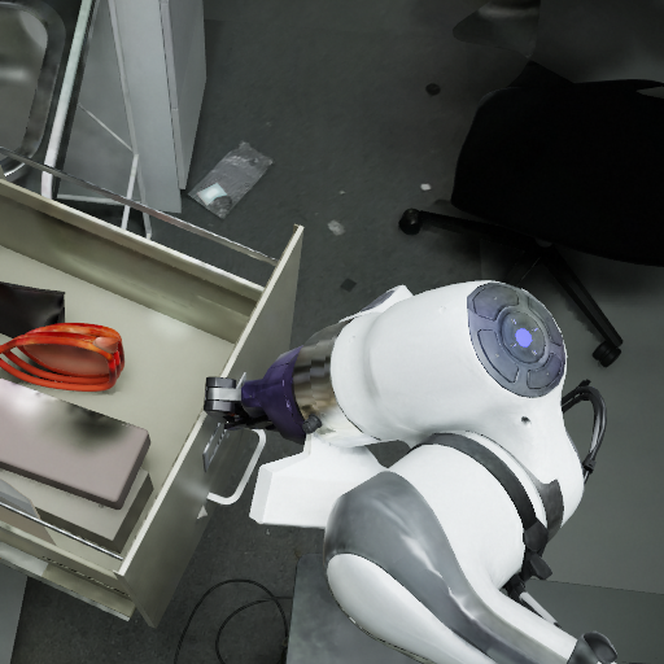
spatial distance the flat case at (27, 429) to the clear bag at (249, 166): 1.7 meters
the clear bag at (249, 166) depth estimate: 2.4 meters
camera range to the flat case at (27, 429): 0.9 meters
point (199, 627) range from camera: 1.9 meters
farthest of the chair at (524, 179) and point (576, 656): the chair at (524, 179)
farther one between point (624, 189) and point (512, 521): point (624, 189)
